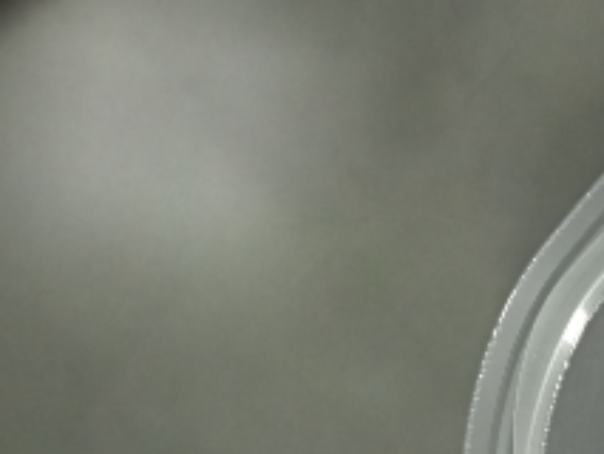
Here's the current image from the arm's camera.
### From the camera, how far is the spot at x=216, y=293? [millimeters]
~226 mm

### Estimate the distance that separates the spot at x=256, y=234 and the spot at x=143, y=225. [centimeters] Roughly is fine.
~2 cm

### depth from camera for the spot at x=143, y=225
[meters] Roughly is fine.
~0.23 m

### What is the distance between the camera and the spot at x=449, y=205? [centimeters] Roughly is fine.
~23 cm

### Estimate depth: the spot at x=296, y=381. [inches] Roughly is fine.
~9 in

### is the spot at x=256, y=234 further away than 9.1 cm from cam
yes

